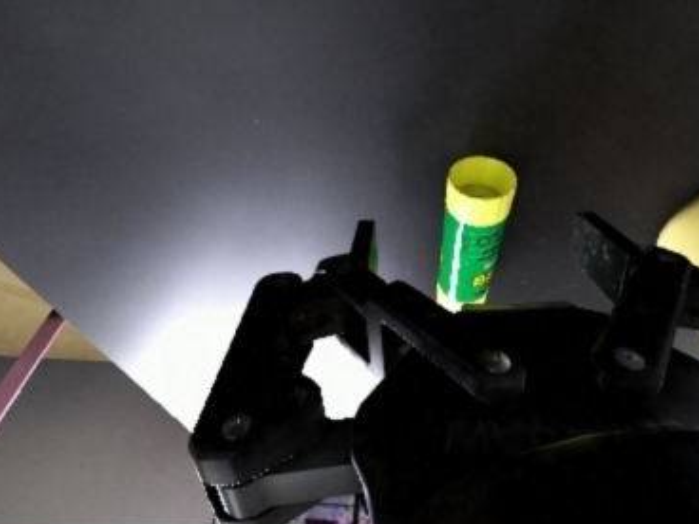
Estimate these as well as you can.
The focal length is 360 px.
To grasp pixel (270,198), the jaws have to slide left.
The axial distance from the jaws to pixel (270,198) is twenty-one millimetres.
The camera depth at pixel (418,268) is two hundred thirty-eight millimetres.
In the left-right direction, pixel (418,268) is displaced from the claw by eighteen millimetres to the left.
